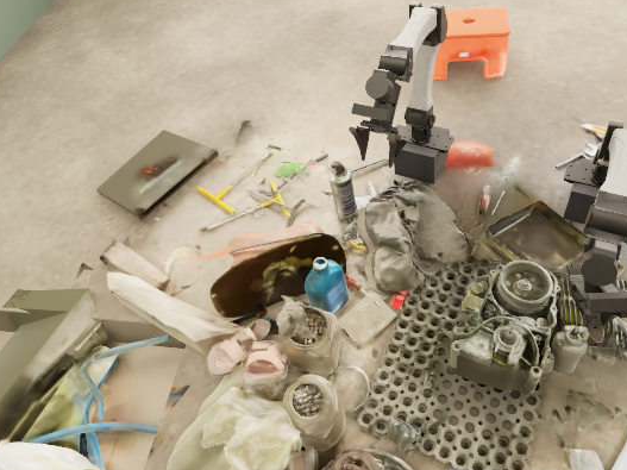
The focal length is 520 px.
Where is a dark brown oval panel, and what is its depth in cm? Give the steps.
Position in the image: (257, 268)
Opposite edges: (210, 296), (330, 234)
Size in the image = sqrt((330 - 210)**2 + (296 - 234)**2) = 135 px
Physical size ~ 36.3 cm
Distance = focal length * physical size / size in the image = 520 * 36.3 / 135 = 139.8 cm
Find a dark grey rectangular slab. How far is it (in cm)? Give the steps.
Position in the image: (168, 170)
Opposite edges: (117, 205), (192, 141)
Size in the image = sqrt((192 - 117)**2 + (205 - 141)**2) = 99 px
Physical size ~ 37.7 cm
Distance = focal length * physical size / size in the image = 520 * 37.7 / 99 = 198.0 cm
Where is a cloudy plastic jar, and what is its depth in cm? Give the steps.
Position in the image: (319, 438)
Opposite edges: (298, 377), (333, 446)
Size in the image = sqrt((333 - 298)**2 + (446 - 377)**2) = 77 px
Physical size ~ 19.1 cm
Distance = focal length * physical size / size in the image = 520 * 19.1 / 77 = 129.0 cm
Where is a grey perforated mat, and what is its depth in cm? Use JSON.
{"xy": [407, 333], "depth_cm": 139.8}
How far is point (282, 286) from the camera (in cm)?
147.1
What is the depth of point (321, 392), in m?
1.164
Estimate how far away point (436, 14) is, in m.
1.381
